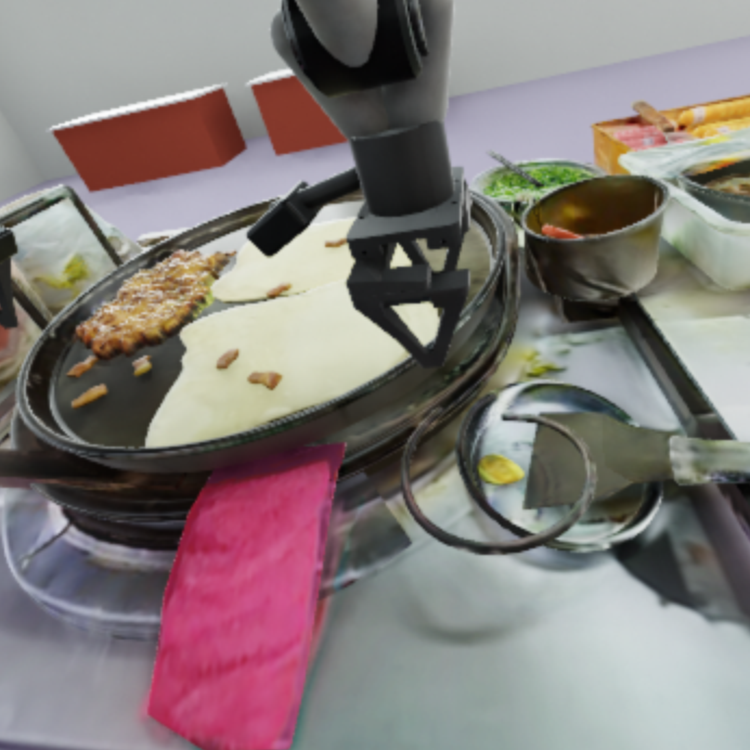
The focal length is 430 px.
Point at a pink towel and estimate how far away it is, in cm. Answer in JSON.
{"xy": [224, 675], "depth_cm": 27.3}
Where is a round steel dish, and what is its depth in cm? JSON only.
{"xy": [508, 501], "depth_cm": 33.6}
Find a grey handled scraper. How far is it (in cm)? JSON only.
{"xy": [729, 458], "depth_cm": 29.0}
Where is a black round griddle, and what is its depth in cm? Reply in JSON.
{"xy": [131, 408], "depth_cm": 42.6}
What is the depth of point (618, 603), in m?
0.272
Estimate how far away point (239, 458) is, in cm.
34.2
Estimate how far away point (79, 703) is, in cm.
28.7
